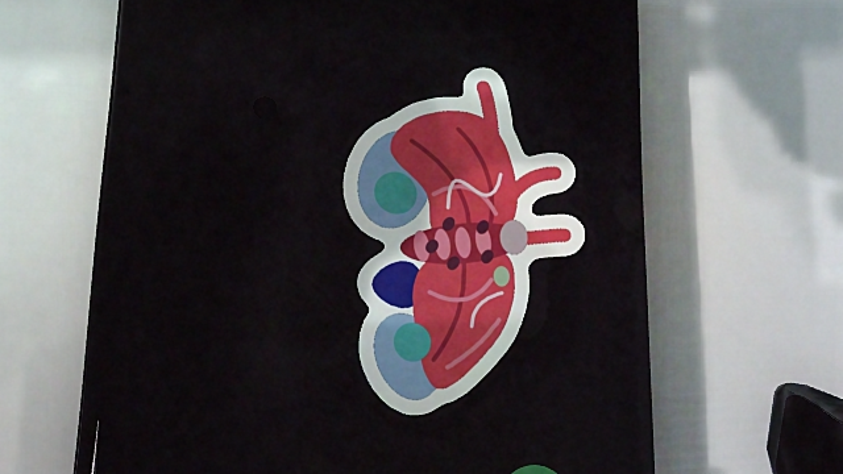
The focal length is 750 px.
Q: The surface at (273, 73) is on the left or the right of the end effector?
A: The surface at (273, 73)? left.
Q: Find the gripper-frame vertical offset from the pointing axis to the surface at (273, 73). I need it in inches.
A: In the gripper's frame, the vertical correction needed to align with the surface at (273, 73) is 1.4 in up.
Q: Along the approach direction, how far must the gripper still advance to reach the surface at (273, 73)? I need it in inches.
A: 1.7 in in the pointing direction.
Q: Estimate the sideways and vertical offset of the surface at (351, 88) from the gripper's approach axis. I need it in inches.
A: Move 0.1 in to the left and 1.3 in up.
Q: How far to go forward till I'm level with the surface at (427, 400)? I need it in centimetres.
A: Roughly 2.2 cm ahead of the tips.
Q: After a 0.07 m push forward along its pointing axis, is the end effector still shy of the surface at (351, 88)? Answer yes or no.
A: no
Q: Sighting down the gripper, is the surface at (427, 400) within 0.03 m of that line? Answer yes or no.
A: yes
